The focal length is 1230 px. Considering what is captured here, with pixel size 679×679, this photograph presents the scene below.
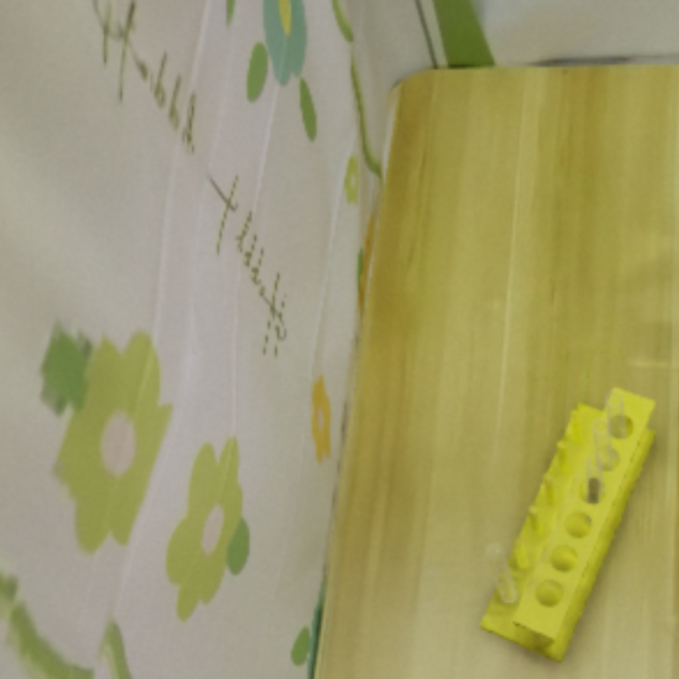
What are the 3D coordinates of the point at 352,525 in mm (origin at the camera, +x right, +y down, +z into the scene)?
(12, 178, 1176)

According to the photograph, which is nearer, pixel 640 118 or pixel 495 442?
pixel 495 442

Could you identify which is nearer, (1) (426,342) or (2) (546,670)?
(2) (546,670)

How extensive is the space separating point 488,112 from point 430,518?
46.2 cm

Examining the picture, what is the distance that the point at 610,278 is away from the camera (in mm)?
1230

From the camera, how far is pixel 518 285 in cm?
124.8

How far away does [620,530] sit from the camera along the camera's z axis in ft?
3.676

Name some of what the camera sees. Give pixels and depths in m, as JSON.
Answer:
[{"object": "yellow test tube rack", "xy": [548, 599], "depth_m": 1.095}]

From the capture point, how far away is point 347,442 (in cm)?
121.3

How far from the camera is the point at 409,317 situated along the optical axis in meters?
1.258

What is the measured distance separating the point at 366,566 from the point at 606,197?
454 millimetres

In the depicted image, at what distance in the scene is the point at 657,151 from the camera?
1.282m

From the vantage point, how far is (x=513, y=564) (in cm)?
111.5

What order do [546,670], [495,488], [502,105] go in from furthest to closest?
[502,105]
[495,488]
[546,670]

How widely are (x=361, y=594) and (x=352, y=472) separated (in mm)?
122

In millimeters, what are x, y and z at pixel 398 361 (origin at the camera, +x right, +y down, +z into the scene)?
(60, 22, 1240)

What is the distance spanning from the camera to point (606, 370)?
1.189 metres

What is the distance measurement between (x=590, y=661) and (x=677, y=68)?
25.18 inches
